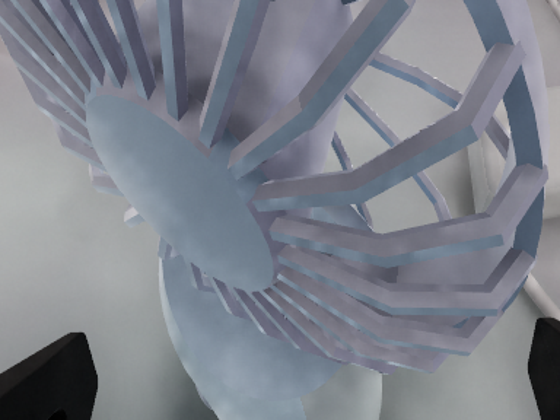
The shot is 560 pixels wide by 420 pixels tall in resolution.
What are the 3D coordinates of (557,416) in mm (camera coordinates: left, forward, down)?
(-50, 101, 37)

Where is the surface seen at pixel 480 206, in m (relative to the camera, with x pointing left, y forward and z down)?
(-0.059, 0.165, -0.001)

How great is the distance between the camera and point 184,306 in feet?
0.30

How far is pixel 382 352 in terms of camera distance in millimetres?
57

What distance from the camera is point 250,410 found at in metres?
0.09

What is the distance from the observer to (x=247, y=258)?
2.10 inches

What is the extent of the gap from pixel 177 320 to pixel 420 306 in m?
0.06

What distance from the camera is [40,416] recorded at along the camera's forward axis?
0.10m

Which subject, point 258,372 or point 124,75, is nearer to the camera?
point 124,75

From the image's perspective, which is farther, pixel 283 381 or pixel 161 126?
pixel 283 381

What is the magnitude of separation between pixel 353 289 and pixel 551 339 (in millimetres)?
72

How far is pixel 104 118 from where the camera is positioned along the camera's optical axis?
2.04 inches

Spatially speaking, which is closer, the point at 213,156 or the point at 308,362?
the point at 213,156

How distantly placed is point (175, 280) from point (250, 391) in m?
0.02

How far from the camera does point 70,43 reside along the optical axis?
4.8 cm

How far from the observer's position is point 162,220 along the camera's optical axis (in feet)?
0.20

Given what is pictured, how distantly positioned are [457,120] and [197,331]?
0.215 ft
